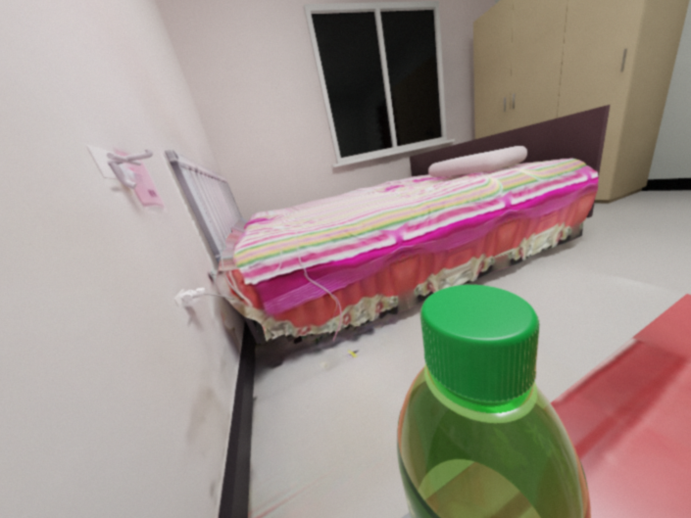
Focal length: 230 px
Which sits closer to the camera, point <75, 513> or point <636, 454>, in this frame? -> point <636, 454>
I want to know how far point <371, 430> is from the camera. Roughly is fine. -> 69 centimeters
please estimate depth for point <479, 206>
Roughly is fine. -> 111 centimeters
